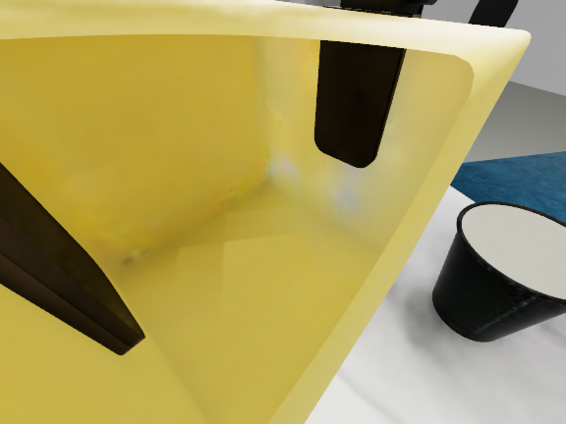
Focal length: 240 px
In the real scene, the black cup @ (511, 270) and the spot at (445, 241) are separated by 81 mm, point to point.
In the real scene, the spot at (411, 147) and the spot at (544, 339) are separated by 250 mm, point to point.
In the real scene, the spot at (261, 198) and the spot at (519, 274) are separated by 228 mm, point to point.
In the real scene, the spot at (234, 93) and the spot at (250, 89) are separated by 7 mm, point to point.
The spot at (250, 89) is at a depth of 85 mm.
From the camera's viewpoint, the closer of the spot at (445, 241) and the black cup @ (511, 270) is the black cup @ (511, 270).
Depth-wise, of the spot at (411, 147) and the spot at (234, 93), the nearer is the spot at (411, 147).
